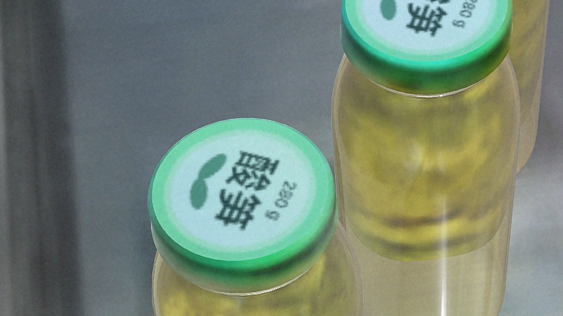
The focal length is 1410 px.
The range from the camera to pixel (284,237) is 36.9cm.
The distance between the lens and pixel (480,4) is 41.9cm.
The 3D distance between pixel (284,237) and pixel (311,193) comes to 1.6cm.
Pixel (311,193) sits 37.7cm from the camera.
